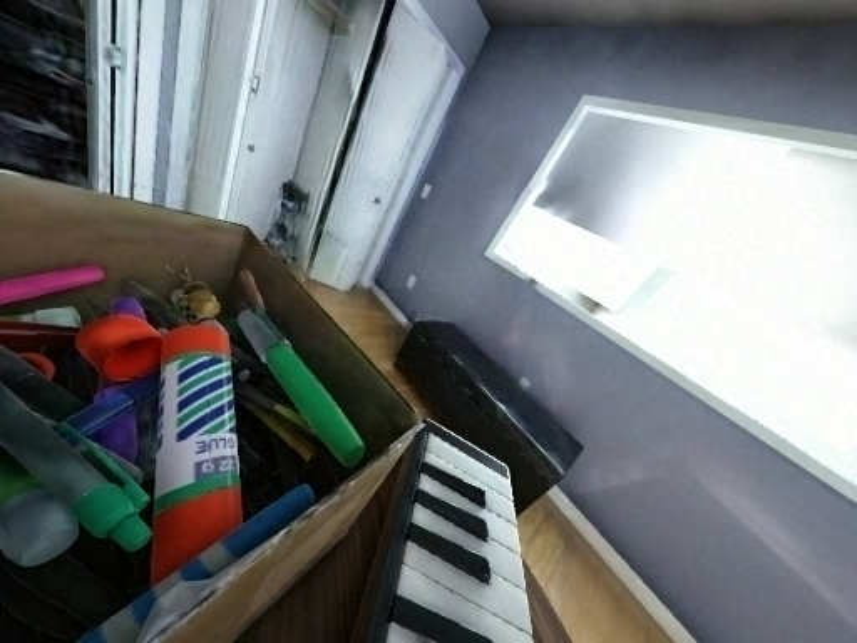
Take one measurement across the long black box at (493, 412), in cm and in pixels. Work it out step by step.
True span ≈ 119.5 cm
Opposite edges: (416, 318), (553, 486)
Apparent span = √((553 − 416)² + (486 − 318)²) = 217 px
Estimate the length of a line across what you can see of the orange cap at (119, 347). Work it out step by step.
True span ≈ 3.2 cm
Opposite edges: (119, 314), (119, 380)
Apparent span = 380 − 314 = 66 px
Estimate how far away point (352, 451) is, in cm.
12.1
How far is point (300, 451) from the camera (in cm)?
14.9
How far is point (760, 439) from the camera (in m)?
1.113
